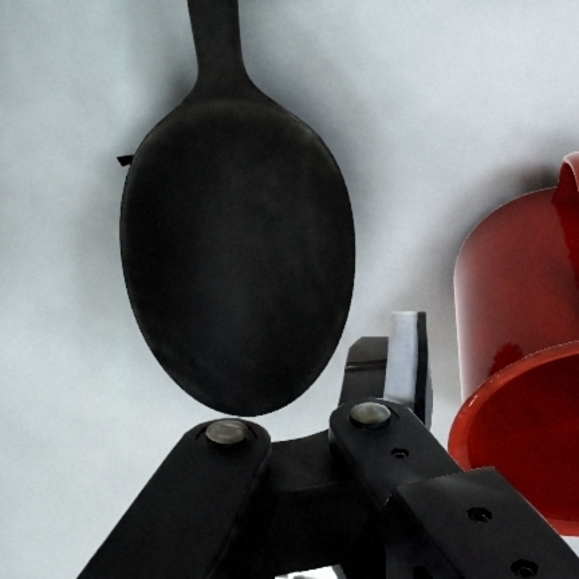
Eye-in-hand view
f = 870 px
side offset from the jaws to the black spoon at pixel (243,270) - 0.09 metres left.
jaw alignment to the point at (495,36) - 0.01 metres left, then 0.05 metres up.
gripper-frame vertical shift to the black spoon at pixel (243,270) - 0.03 metres down.
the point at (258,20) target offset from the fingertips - 0.08 metres left, then 0.05 metres up, then 0.11 metres forward.
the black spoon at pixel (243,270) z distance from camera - 0.30 metres.
